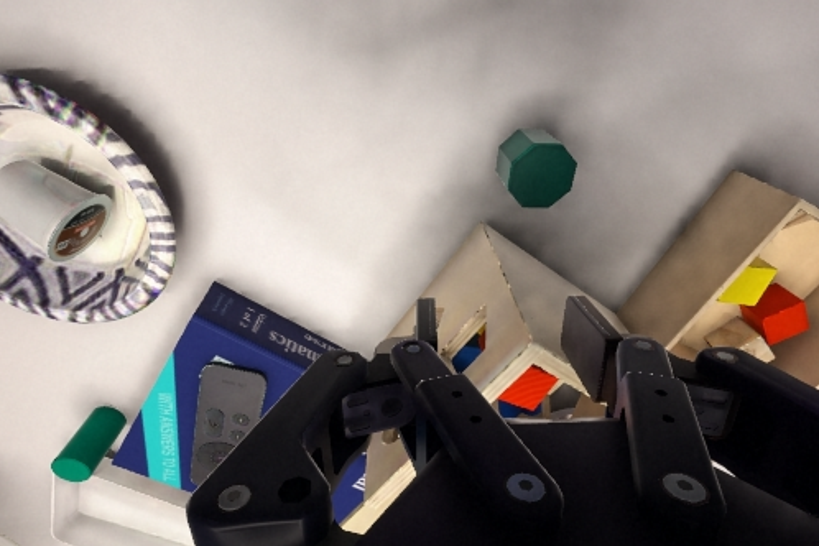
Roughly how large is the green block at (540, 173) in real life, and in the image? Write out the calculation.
Actual span ≈ 5.1 cm
Edges: (509, 135), (560, 198)
Span in pixels = √((560 − 509)² + (198 − 135)²) = 81 px
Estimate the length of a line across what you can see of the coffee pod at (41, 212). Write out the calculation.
Actual span ≈ 4.1 cm
Edges: (30, 238), (59, 176)
Span in pixels = √((59 − 30)² + (238 − 176)²) = 68 px
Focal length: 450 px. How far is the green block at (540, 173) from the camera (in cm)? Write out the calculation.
Depth = focal length × actual span ÷ span in pixels = 450 × 5.1 ÷ 81 = 28.3 cm
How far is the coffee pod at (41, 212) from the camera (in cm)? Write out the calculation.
Depth = focal length × actual span ÷ span in pixels = 450 × 4.1 ÷ 68 = 27.1 cm
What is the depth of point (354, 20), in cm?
24.8
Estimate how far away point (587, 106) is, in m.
0.274
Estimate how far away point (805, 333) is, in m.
0.341
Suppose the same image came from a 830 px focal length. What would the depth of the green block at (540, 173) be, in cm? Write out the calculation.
Depth = focal length × actual span ÷ span in pixels = 830 × 5.1 ÷ 81 = 52.3 cm
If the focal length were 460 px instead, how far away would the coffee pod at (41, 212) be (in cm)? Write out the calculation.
Depth = focal length × actual span ÷ span in pixels = 460 × 4.1 ÷ 68 = 27.7 cm
